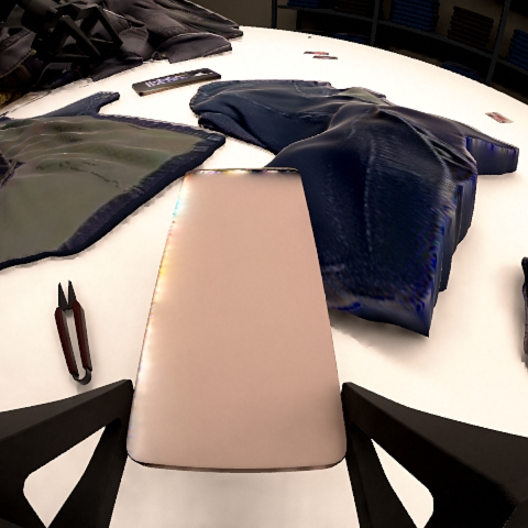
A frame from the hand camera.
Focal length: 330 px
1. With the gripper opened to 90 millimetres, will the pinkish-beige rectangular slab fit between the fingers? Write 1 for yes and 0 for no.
1
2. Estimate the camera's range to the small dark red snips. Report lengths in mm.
approximately 188 millimetres
